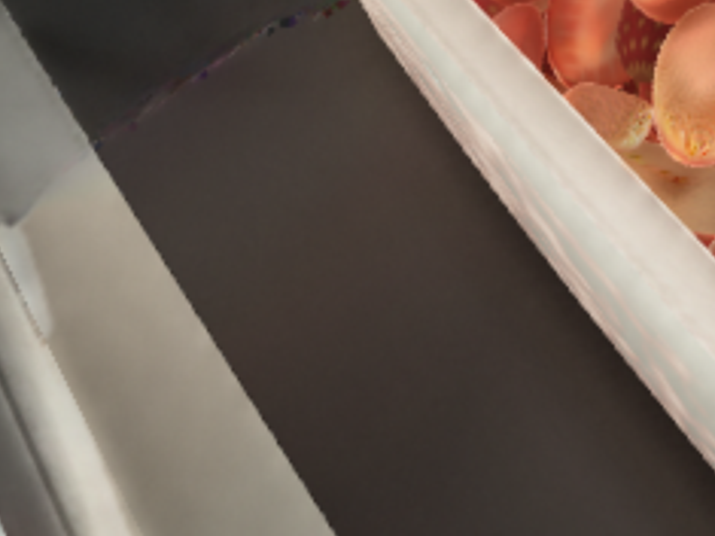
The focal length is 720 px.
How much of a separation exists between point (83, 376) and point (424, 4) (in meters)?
0.18

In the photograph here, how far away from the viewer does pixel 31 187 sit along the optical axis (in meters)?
0.28

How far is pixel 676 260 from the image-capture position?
0.241ft

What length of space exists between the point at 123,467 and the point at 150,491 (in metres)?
0.01

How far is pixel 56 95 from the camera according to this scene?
0.952 ft

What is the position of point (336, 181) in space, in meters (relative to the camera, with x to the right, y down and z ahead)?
(-0.006, -0.026, 0.226)

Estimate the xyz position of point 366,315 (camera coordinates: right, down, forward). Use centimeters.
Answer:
(0.3, 1.4, 20.5)

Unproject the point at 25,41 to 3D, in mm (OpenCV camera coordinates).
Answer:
(-132, -89, 304)

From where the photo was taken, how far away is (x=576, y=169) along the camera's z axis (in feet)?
0.27

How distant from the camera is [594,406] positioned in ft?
0.57

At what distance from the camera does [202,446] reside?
0.21 metres

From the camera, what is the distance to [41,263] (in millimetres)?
260

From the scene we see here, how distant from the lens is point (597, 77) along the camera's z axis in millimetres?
146

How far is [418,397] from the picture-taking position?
19.0 centimetres
